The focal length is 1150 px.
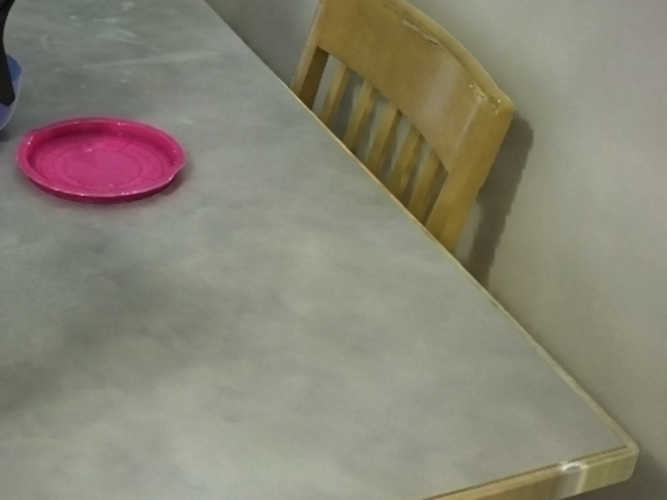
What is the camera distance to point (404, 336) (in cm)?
103.9

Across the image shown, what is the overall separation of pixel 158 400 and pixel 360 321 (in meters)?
0.215

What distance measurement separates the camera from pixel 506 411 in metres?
0.964

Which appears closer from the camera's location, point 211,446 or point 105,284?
point 211,446

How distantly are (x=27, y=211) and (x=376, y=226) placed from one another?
1.162 ft

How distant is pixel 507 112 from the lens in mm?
1171

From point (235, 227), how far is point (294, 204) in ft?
0.271

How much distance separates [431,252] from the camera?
1.170 m

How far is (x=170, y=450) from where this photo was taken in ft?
2.881

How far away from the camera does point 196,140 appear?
1.322 meters

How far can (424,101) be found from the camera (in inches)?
51.37

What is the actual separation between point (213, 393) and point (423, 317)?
0.748 feet

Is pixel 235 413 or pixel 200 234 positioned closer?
pixel 235 413

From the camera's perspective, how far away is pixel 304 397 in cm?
95.0

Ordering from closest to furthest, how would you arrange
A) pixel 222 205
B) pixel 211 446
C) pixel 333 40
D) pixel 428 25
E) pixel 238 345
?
pixel 211 446
pixel 238 345
pixel 222 205
pixel 428 25
pixel 333 40

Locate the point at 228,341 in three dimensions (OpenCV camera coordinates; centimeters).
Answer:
(-9.1, 8.0, 100.3)

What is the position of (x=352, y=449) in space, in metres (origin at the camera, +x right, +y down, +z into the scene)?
(0.015, 0.156, 0.902)

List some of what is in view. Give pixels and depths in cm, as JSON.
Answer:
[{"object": "pink lid", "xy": [91, 171], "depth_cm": 123.0}, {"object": "wooden chair", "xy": [455, 95], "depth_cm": 124.4}]
